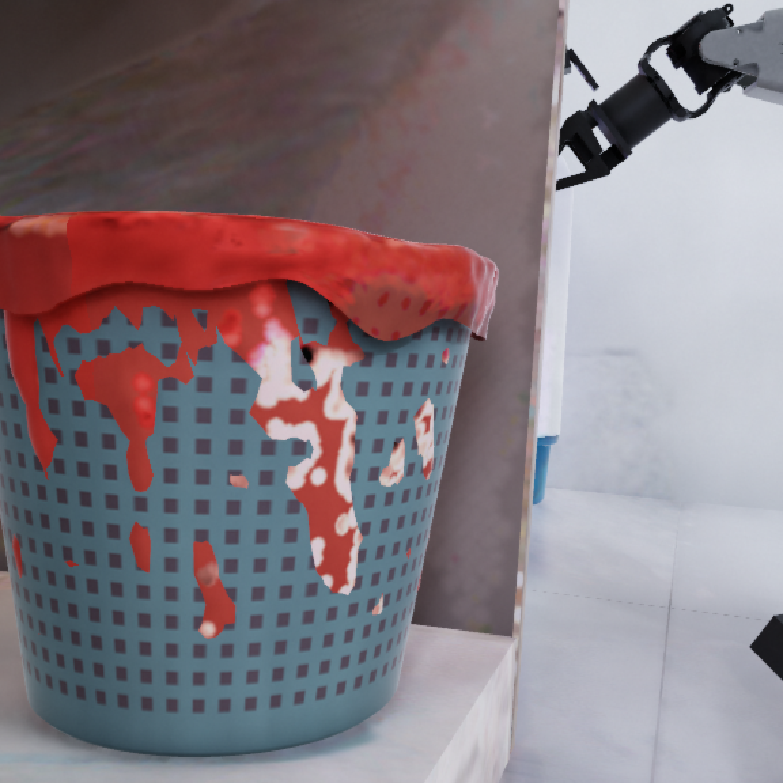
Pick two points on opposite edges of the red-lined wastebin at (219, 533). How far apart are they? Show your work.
Physical span ~ 23.9 cm
Endpoints: (219, 213), (219, 757)
Span in the image = 757 - 213 = 544 px
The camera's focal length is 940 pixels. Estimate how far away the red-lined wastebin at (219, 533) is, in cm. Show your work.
Distance from the camera = focal length * physical span / span in the image = 940 * 23.9 / 544 = 41.3 cm
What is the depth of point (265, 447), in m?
0.396
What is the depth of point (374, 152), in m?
0.637
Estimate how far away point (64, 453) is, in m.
0.400
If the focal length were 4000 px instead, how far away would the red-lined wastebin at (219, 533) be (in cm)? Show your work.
Distance from the camera = focal length * physical span / span in the image = 4000 * 23.9 / 544 = 175.7 cm
